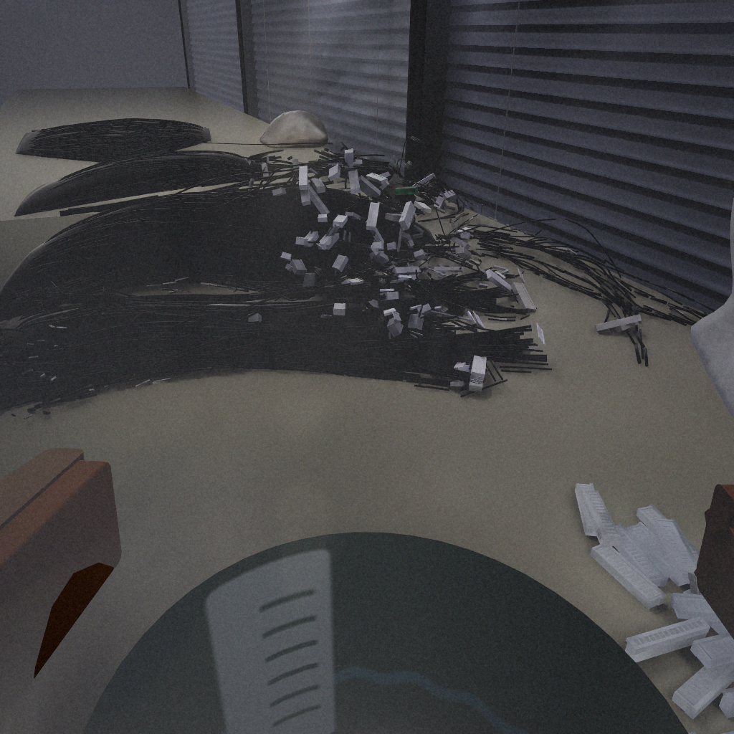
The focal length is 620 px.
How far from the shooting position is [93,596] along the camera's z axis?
0.204 ft

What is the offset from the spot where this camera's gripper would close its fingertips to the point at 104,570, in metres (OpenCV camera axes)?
(-0.031, 0.005, -0.001)

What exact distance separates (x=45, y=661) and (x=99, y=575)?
1.0cm

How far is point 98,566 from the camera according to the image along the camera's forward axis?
0.063m

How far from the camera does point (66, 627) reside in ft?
0.187

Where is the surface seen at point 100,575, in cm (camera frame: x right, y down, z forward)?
(-2.7, 2.1, 6.3)

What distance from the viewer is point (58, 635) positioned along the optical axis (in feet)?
0.183

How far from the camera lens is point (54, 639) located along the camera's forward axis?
55 millimetres

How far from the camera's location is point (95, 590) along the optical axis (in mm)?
63

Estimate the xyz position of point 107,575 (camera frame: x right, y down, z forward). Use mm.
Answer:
(-27, 22, 65)

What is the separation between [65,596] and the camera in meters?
0.057

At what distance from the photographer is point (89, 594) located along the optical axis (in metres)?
0.061

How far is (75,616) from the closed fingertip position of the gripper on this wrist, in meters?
0.033

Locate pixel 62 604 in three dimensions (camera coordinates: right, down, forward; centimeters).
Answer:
(-2.8, 2.2, 5.6)

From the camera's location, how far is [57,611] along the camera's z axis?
5.6 cm
